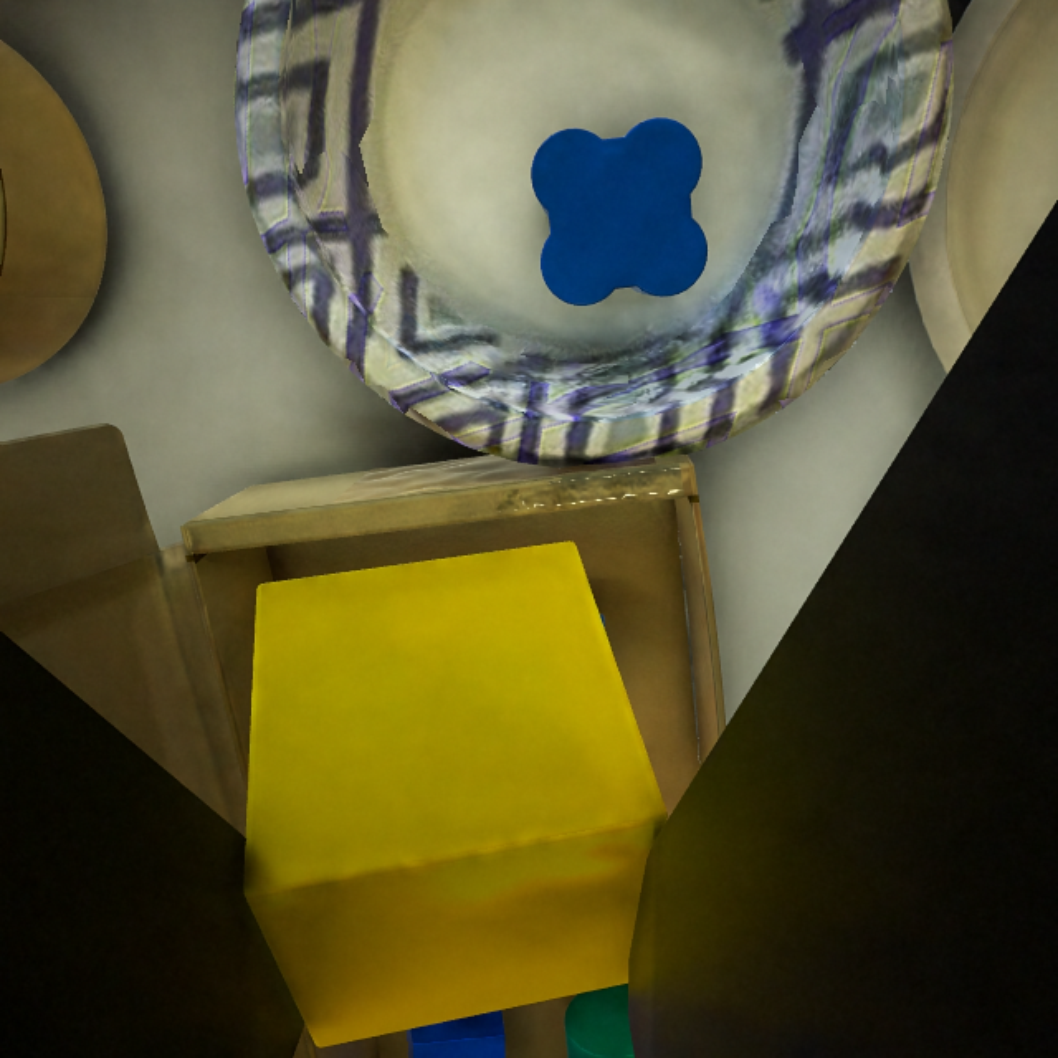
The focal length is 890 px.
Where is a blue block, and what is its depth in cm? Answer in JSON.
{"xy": [630, 223], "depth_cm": 18.8}
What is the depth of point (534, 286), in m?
0.232
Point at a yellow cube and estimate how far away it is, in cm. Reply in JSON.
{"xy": [392, 696], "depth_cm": 6.9}
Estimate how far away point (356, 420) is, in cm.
24.6
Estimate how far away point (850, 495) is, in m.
0.243
